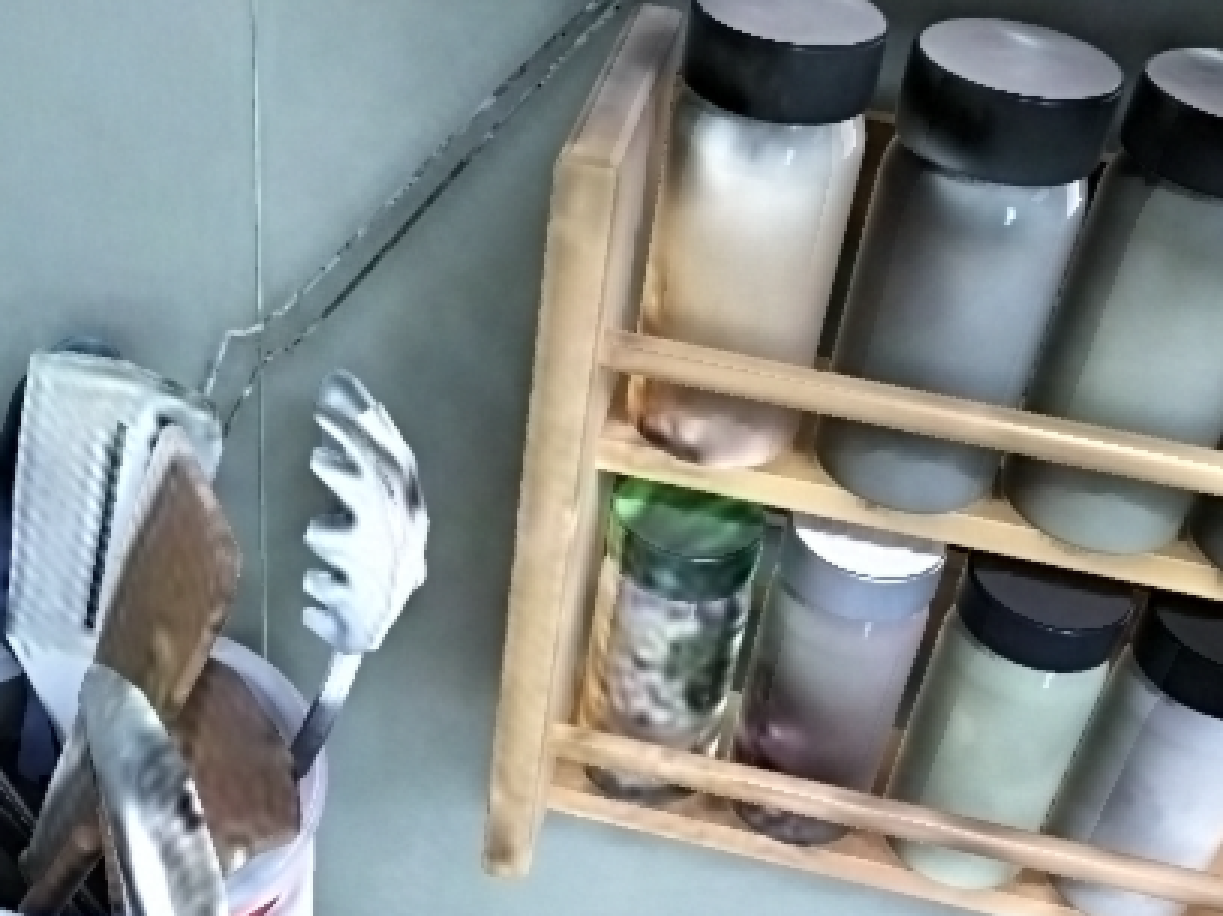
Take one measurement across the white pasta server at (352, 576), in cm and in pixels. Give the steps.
Actual size ≈ 3.5 cm
Edges: (303, 573), (423, 582)
Size in pixels = √((423 - 303)² + (582 - 573)²) = 120 px
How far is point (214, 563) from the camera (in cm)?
40.1
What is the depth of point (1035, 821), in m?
0.45
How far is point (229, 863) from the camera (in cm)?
45.7
